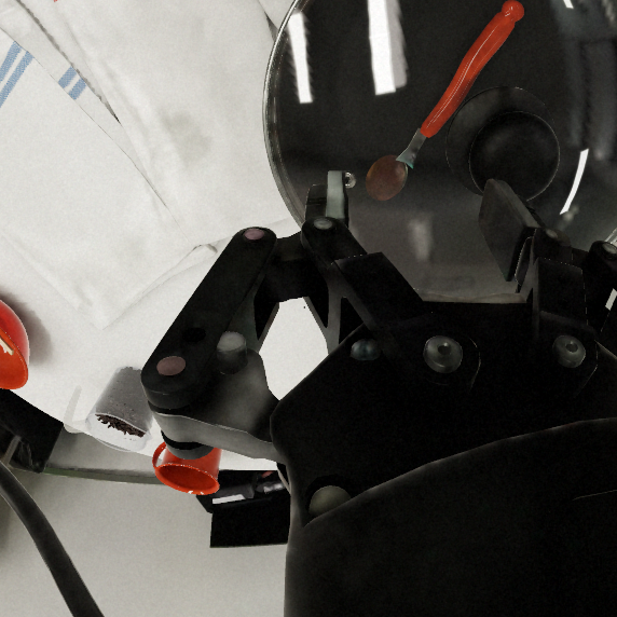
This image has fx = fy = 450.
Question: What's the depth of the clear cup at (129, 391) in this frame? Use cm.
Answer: 50.6 cm

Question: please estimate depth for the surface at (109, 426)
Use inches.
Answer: 20.7 in

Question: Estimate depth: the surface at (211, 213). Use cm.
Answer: 37.8 cm

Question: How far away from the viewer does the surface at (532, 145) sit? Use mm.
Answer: 169 mm

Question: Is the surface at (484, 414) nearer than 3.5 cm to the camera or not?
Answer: no

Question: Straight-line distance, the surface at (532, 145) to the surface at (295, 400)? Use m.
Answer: 0.160 m

